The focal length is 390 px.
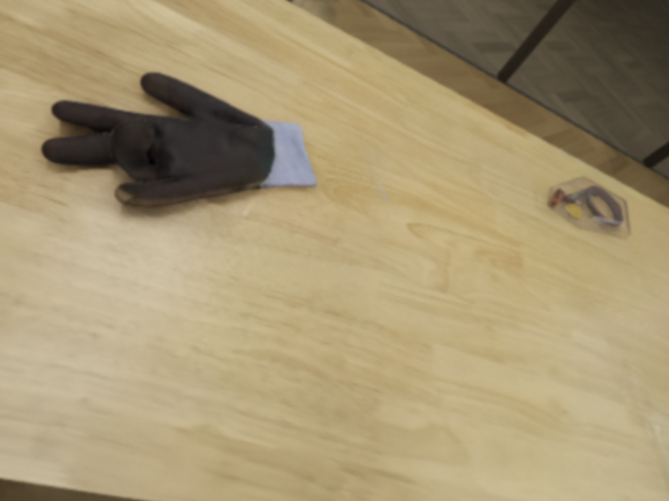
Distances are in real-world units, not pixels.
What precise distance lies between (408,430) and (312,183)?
215mm

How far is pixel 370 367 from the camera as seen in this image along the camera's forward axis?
28.5 cm

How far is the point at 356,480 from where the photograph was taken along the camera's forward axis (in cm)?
24.2

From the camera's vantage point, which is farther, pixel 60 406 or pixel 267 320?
pixel 267 320

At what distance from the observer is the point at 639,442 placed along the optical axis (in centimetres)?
34.3

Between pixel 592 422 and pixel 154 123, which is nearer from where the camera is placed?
pixel 154 123

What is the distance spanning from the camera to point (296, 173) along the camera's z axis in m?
0.345

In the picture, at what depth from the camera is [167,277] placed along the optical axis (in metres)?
0.266

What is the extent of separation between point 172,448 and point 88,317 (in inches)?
3.57

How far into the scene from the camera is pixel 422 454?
26.5 centimetres

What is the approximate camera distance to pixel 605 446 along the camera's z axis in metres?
0.326

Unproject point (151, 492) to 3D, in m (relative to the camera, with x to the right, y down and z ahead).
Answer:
(-0.095, 0.126, 0.206)

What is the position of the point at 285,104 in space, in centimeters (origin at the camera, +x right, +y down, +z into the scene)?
(-4.6, -14.3, 39.3)

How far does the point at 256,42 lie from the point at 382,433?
0.396 metres

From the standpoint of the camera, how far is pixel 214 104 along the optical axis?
336 millimetres

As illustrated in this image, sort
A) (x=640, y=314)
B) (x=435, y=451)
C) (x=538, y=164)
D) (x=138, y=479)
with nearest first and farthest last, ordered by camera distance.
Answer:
(x=138, y=479) → (x=435, y=451) → (x=640, y=314) → (x=538, y=164)

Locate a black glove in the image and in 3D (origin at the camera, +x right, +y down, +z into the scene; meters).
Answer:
[186,160], at (-0.109, -0.066, 0.302)

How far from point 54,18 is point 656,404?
2.173ft
